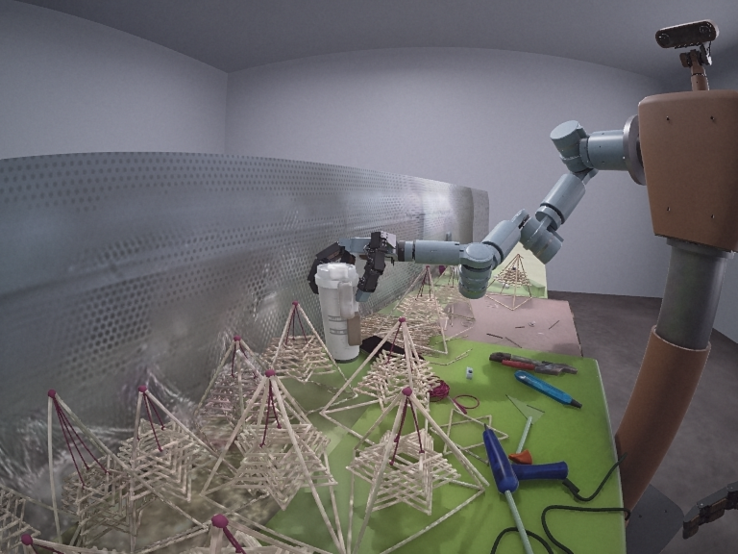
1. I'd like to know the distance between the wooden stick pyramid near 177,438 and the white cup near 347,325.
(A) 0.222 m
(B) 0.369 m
B
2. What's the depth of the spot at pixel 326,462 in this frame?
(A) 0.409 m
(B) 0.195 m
A
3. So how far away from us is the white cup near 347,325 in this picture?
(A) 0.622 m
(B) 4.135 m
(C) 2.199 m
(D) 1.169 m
A
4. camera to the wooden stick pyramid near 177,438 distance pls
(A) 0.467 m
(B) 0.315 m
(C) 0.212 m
B
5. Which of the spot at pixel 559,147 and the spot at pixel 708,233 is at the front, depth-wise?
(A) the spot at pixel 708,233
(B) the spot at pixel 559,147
A
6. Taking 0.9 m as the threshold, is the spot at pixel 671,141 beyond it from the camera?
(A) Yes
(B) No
B
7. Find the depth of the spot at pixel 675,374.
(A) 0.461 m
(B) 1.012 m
A
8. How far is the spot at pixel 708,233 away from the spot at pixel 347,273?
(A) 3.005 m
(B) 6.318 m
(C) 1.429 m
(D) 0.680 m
D
